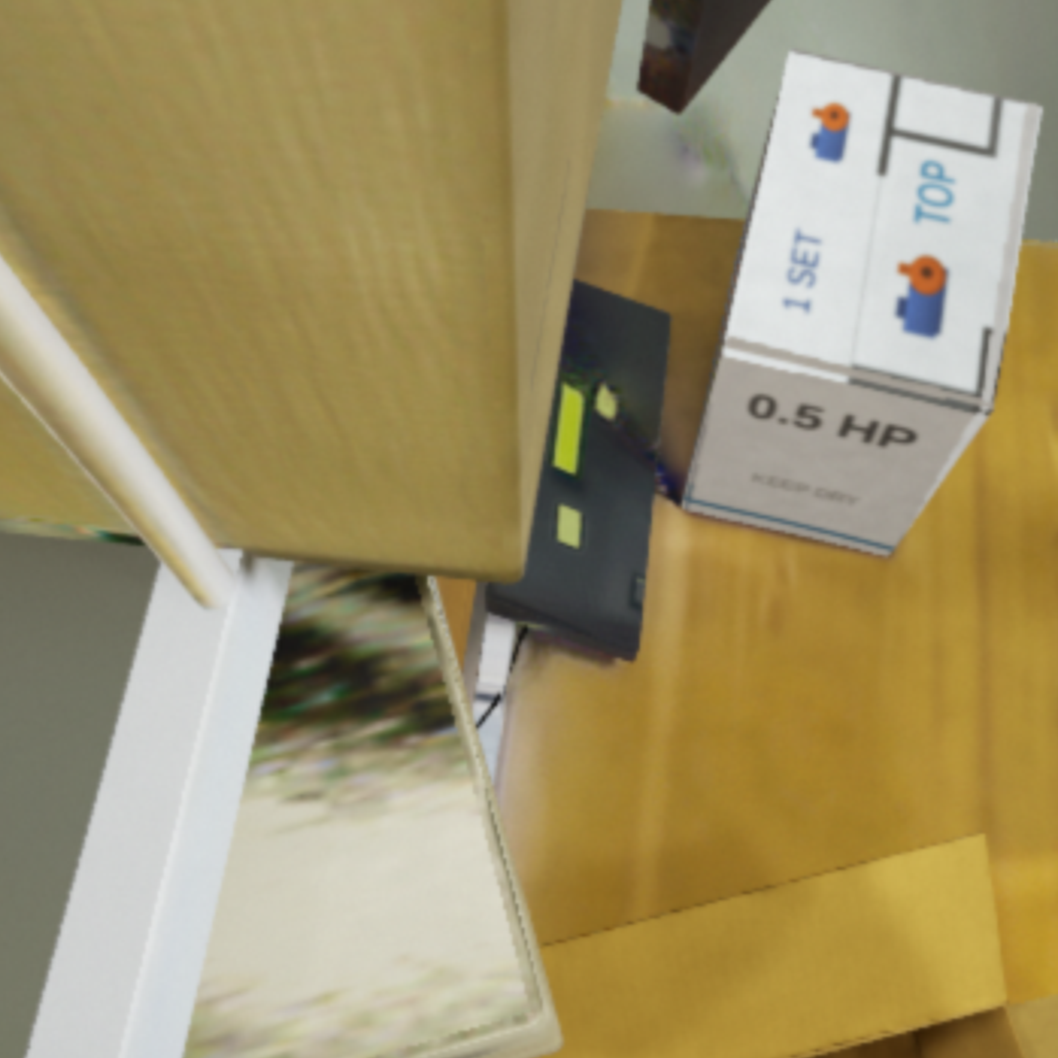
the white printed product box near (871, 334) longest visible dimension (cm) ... 36.9
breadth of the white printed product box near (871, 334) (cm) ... 19.7
